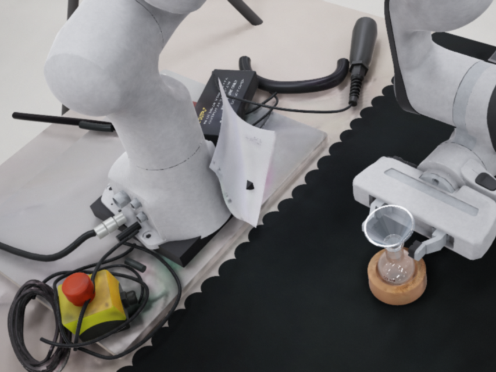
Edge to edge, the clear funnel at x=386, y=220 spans 6.4 cm.
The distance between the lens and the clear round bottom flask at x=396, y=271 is 97.1 cm.
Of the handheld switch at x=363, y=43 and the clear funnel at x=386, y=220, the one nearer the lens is the clear funnel.
